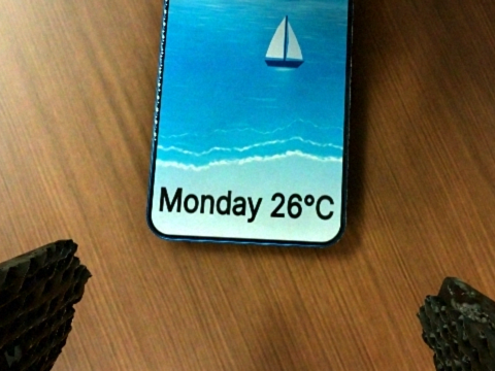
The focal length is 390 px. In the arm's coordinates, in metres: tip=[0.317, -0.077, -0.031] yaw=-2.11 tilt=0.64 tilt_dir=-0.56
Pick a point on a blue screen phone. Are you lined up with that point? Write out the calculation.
Blue screen phone: at (266, 83)
Going straight down, the gripper lands at: (256, 258)
Offset right in the image: about -0.003 m
Offset up in the image: about 0.069 m
Image right, in the arm's axes = (cos(yaw), sin(yaw)) = (cos(-2.11), sin(-2.11)) = (-0.513, -0.858)
Image up, in the arm's axes = (-sin(yaw), cos(yaw)) = (0.858, -0.513)
Move = offset right * image right + offset up * image up = -0.003 * (-0.513, -0.858) + 0.069 * (0.858, -0.513) = (0.061, -0.033) m
Target = tip + move = (0.317, -0.077) + (0.061, -0.033) = (0.378, -0.110) m
Length of the move = sqrt(0.061^2 + (-0.033)^2) = 0.069 m
Lined up (within 0.02 m)? 0.069 >= 0.02, so no
